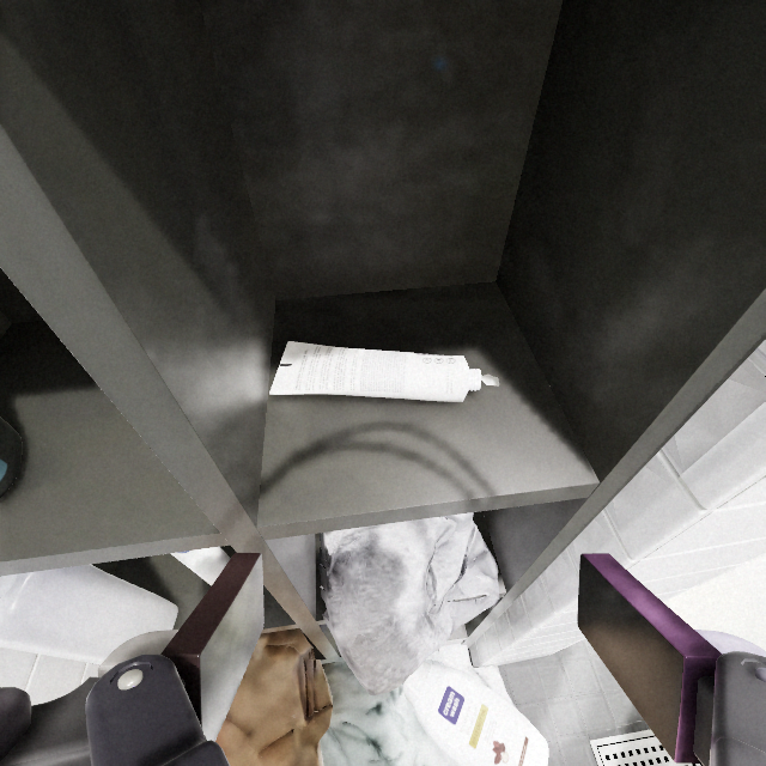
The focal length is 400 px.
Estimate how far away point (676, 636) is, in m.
0.075
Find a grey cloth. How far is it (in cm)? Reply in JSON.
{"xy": [407, 601], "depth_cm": 33.9}
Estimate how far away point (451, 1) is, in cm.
21.5
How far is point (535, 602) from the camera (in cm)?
40.0
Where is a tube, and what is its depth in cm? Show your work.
Pixel: (317, 374)
Edge pixels: (278, 367), (481, 376)
Span in pixels = √((481 - 278)² + (376 - 367)²) = 203 px
Real span ≈ 13.5 cm
Distance = focal length × real span / span in pixels = 400 × 13.5 / 203 = 26.6 cm
